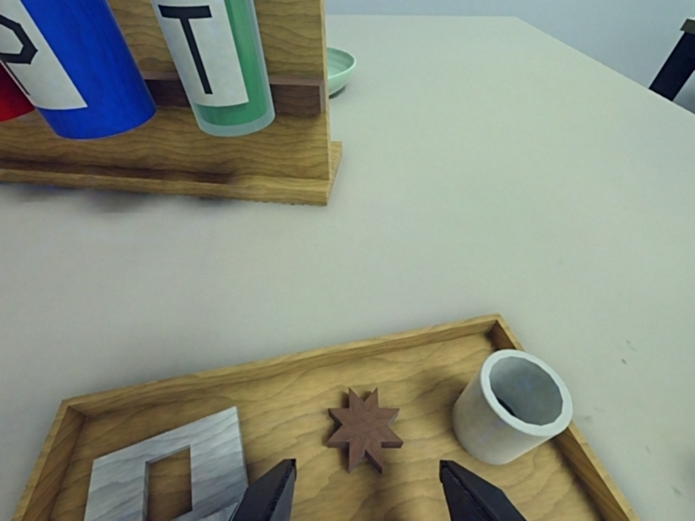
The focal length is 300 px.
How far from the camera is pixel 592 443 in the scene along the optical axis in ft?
0.36

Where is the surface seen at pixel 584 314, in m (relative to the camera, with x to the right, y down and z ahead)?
(0.116, 0.026, 0.149)

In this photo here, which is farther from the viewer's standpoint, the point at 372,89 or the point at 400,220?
the point at 372,89

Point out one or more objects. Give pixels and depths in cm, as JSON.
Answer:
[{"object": "cup", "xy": [501, 428], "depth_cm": 8.3}, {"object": "purple-lidded green jar", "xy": [218, 79], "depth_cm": 12.4}, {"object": "star", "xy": [367, 438], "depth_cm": 10.0}]

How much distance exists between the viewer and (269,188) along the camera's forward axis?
0.677ft

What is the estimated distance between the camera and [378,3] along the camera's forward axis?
1.09 metres

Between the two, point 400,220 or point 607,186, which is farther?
point 607,186

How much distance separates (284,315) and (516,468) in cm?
10.8

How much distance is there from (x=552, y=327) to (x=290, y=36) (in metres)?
0.19

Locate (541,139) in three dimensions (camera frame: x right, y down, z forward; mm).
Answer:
(183, -114, 285)

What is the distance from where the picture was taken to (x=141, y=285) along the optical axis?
6.41 inches

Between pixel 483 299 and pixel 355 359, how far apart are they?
0.247ft

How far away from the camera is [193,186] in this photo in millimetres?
213

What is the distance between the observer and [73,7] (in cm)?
11.6

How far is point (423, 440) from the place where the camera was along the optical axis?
10.6cm

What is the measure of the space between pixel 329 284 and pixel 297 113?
105 mm

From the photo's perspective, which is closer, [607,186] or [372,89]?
[607,186]

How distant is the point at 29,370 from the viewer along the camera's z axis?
0.13 m
